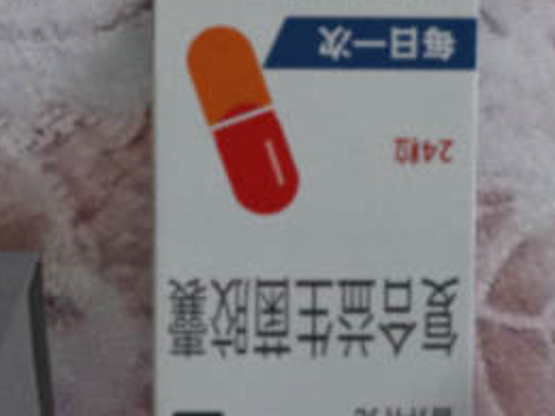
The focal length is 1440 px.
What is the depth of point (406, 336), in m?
0.182
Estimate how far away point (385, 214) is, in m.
0.180
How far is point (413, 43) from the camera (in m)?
0.179
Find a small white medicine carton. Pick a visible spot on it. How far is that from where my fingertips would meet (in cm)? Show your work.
Where the fingertips would meet: pixel (314, 313), depth ≈ 19.5 cm
Small white medicine carton: pixel (323, 259), depth ≈ 18.1 cm
Forward = object depth − fingertip depth = 18.1 − 19.5 = -1.4 cm
Right of the fingertips ≈ 0.1 cm
Down from the fingertips ≈ -0.8 cm
Total distance = √(forward² + right² + down²) = √((-1.4)² + 0.1² + (-0.8)²) = 1.6 cm
